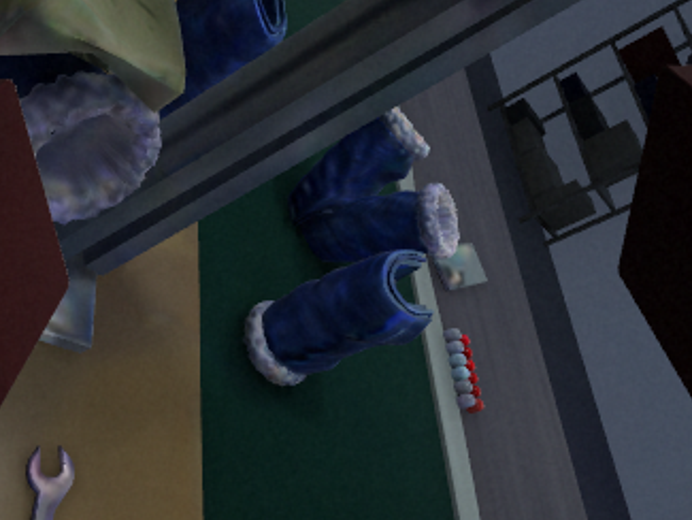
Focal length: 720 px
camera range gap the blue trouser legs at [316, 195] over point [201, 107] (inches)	12.0
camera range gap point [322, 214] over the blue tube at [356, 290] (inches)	6.8
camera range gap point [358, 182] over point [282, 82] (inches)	13.0
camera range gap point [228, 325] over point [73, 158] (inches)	9.9
